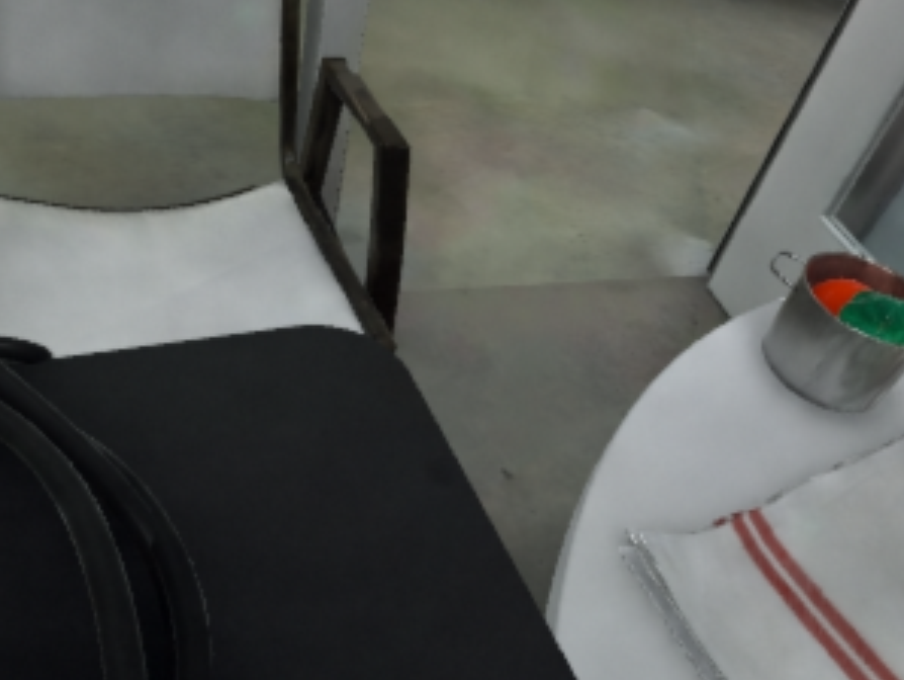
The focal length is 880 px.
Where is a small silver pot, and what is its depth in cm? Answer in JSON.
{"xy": [853, 384], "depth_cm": 56.6}
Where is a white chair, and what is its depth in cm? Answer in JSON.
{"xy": [213, 1], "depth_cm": 109.7}
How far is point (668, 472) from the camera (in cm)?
51.3
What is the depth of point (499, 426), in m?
1.477
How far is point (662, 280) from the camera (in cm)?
190.2
